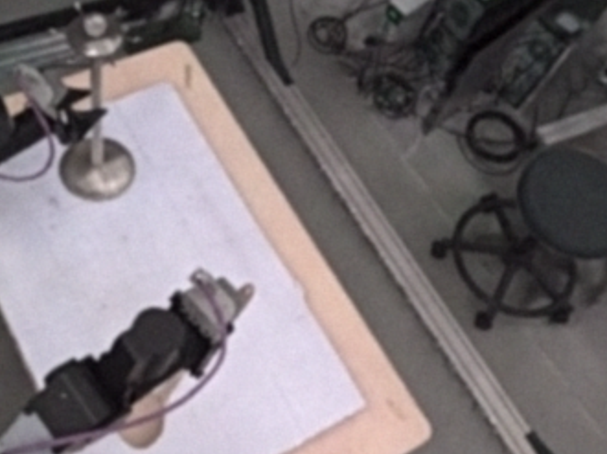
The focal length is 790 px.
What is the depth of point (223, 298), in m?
0.876
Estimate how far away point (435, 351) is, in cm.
219.2
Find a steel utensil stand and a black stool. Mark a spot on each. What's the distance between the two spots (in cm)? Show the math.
Steel utensil stand: at (91, 177), depth ~ 151.5 cm
Black stool: at (572, 212), depth ~ 192.0 cm
Gap across the image ~ 108.9 cm
Depth gap = 192.0 - 151.5 = 40.5 cm
Total distance = sqrt(gap across the image**2 + depth gap**2) = sqrt(108.9**2 + 40.5**2) = 116.2 cm
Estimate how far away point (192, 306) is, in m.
0.892
